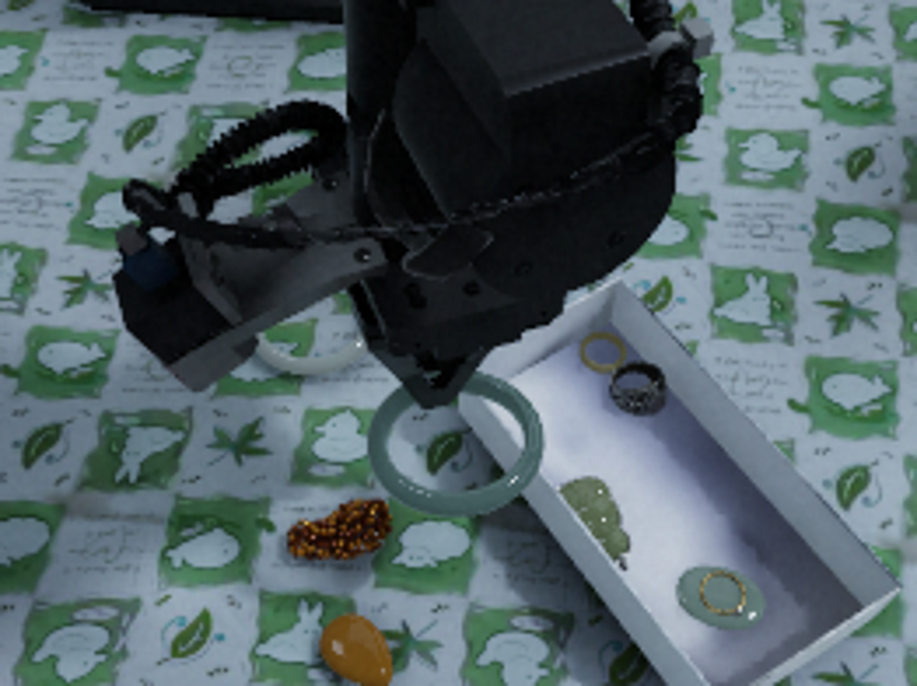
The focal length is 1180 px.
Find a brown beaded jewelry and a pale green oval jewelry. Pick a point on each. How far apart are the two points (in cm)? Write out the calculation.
Brown beaded jewelry: at (362, 516), depth ≈ 54.8 cm
Pale green oval jewelry: at (719, 589), depth ≈ 52.5 cm
Offset in the image plane ≈ 16.2 cm
Depth offset = 54.8 − 52.5 = 2.3 cm
Total distance = √(offset in the image plane² + depth offset²) = √(16.2² + 2.3²) = 16.4 cm
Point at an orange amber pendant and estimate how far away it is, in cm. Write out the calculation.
Pixel: (362, 656)
Edges: (329, 623), (388, 682)
Span in pixels = √((388 − 329)² + (682 − 623)²) = 83 px
Actual span ≈ 3.7 cm
Depth = focal length × actual span / span in pixels = 1180 × 3.7 / 83 = 52.6 cm
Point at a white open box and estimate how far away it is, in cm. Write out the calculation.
Pixel: (782, 526)
Edges: (577, 564), (757, 427)
Span in pixels = √((757 − 577)² + (564 − 427)²) = 226 px
Actual span ≈ 10.1 cm
Depth = focal length × actual span / span in pixels = 1180 × 10.1 / 226 = 52.7 cm
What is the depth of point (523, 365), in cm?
58.1
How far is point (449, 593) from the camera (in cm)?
54.4
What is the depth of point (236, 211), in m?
0.652
